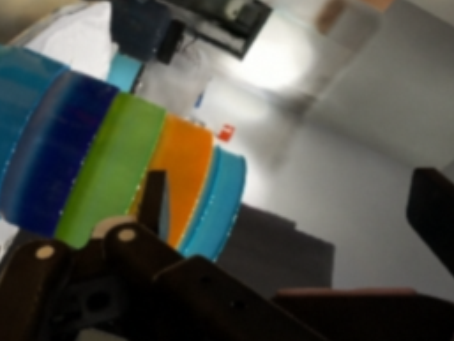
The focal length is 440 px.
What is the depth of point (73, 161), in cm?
19.4
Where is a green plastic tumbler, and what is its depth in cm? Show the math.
Pixel: (103, 179)
Edges: (83, 162), (139, 186)
Apparent size = sqrt((139 - 83)**2 + (186 - 162)**2) = 61 px
Real size ~ 2.7 cm
Distance from the camera = focal length * real size / apparent size = 440 * 2.7 / 61 = 19.5 cm
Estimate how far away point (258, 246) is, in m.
1.193
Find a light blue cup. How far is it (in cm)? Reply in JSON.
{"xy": [232, 182], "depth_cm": 22.7}
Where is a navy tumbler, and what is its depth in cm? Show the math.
Pixel: (34, 195)
Edges: (18, 227), (87, 74)
Apparent size = sqrt((87 - 18)**2 + (227 - 74)**2) = 168 px
Real size ~ 8.1 cm
Distance from the camera = focal length * real size / apparent size = 440 * 8.1 / 168 = 21.2 cm
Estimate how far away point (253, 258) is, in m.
1.172
